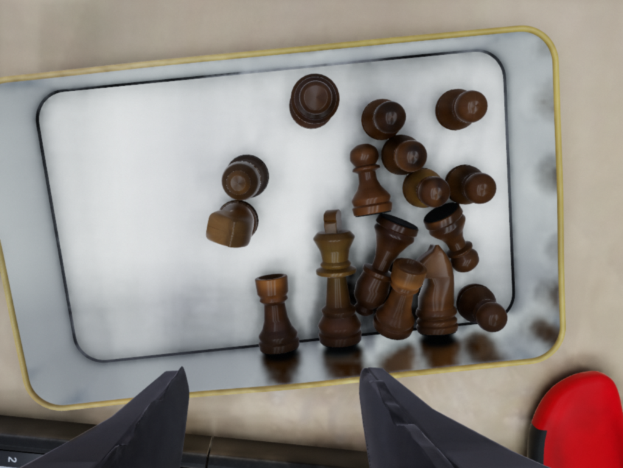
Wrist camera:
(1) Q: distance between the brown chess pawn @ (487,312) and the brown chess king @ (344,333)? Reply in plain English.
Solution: They're about 0.056 meters apart.
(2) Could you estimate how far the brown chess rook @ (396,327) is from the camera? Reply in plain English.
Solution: I'd say 0.228 meters.
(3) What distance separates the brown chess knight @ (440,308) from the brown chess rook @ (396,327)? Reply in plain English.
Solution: Estimated: 0.019 meters.
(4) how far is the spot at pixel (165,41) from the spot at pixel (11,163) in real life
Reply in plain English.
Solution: Approximately 0.075 meters.
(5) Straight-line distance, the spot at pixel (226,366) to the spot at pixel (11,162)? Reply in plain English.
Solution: approx 0.109 meters
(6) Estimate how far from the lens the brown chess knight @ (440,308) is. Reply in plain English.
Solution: It's roughly 0.228 meters from the lens.
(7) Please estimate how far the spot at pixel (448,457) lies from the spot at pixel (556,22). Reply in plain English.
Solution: About 0.204 meters apart.
